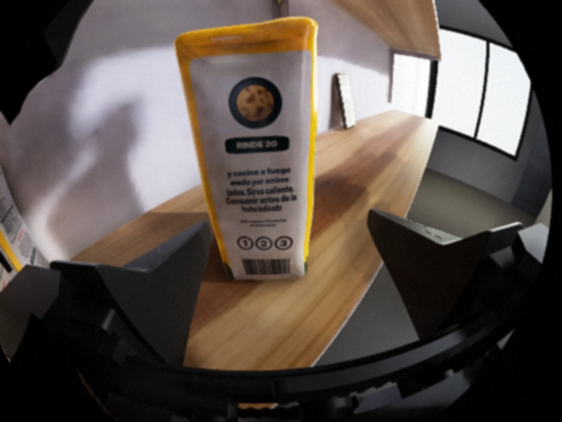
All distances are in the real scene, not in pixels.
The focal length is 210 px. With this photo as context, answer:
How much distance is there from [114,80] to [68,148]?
0.099 metres

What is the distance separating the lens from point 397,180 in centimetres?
32.2

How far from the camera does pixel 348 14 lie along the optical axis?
0.424 meters

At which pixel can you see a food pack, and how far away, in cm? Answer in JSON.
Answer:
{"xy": [247, 66], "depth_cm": 8.7}

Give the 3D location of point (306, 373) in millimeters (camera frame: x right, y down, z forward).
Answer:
(6, 37, 39)

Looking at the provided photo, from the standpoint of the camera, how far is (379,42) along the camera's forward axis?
64.2 cm

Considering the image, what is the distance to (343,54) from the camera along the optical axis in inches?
19.34

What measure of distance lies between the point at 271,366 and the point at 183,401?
0.364 feet

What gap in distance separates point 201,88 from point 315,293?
16.7 centimetres

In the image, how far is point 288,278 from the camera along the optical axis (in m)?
0.183

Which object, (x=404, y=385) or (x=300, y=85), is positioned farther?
(x=300, y=85)

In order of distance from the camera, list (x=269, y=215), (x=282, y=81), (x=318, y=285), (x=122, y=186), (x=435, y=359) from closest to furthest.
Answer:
1. (x=435, y=359)
2. (x=282, y=81)
3. (x=269, y=215)
4. (x=318, y=285)
5. (x=122, y=186)

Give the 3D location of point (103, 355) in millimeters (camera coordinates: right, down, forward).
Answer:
(-46, 38, 33)

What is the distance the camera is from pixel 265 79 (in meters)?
0.092

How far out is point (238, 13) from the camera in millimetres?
241

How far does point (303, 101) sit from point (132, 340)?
0.124 meters

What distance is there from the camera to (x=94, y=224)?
214 mm

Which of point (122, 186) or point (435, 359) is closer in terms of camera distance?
point (435, 359)
